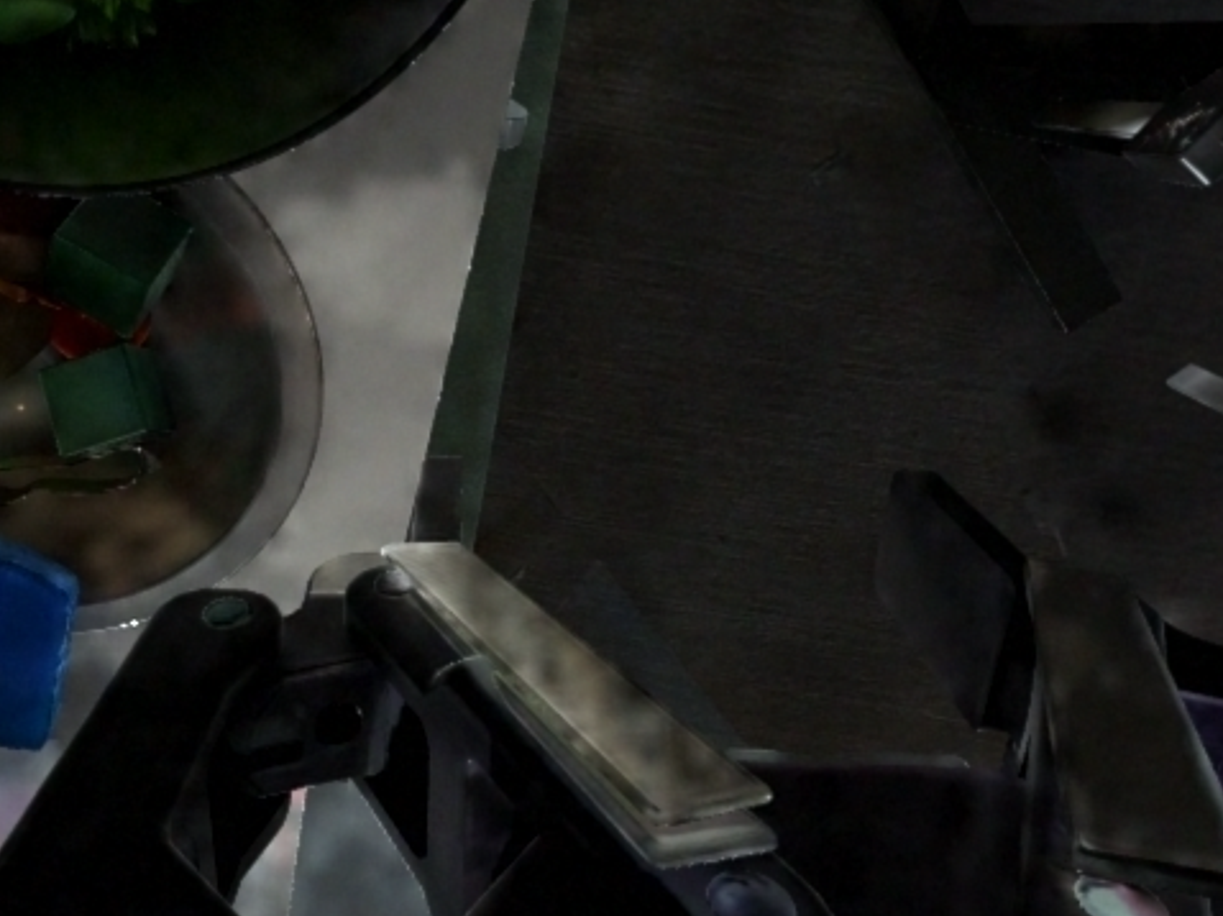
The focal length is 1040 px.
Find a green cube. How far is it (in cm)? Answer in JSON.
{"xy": [108, 408], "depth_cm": 32.8}
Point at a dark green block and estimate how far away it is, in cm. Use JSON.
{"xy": [131, 272], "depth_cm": 30.0}
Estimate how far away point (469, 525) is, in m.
0.790
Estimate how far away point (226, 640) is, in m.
0.108
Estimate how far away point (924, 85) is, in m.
0.985
